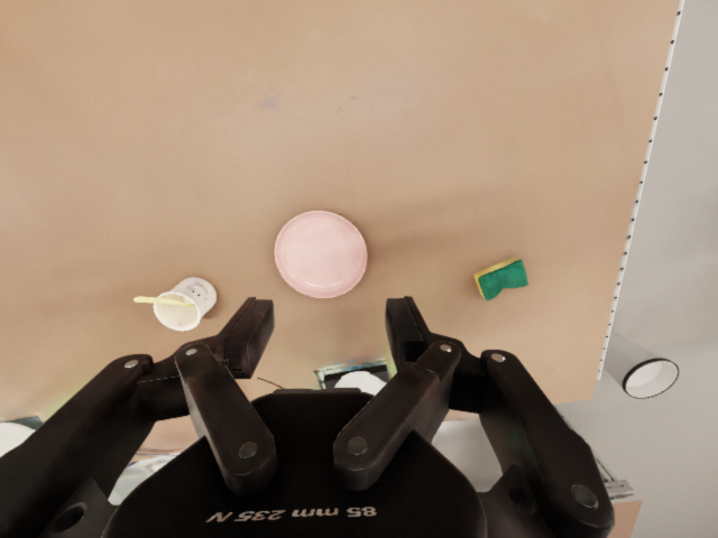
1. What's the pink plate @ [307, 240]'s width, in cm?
approximately 19.9 cm
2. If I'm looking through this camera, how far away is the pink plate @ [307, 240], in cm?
approximately 59.0 cm
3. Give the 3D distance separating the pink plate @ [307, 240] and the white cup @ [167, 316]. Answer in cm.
approximately 34.6 cm
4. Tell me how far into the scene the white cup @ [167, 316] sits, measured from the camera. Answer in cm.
approximately 58.5 cm
